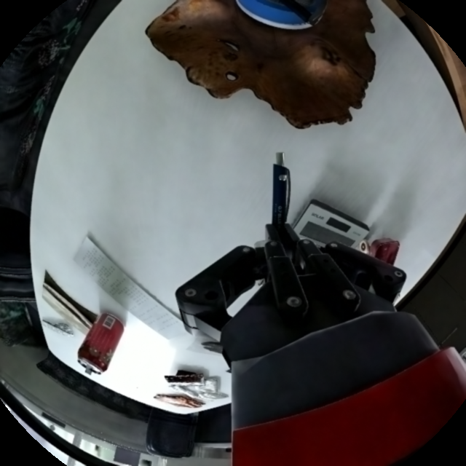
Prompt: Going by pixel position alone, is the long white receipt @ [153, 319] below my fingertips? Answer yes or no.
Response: Yes.

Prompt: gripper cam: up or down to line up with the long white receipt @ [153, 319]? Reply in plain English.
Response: In my own camera frame, to point at the long white receipt I have to go down.

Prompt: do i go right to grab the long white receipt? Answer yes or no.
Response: No

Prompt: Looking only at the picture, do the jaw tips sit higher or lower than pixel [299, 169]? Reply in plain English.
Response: In the picture, the jaw tips appear lower than pixel [299, 169].

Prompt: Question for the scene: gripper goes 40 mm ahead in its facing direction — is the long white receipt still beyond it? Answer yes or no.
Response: Yes

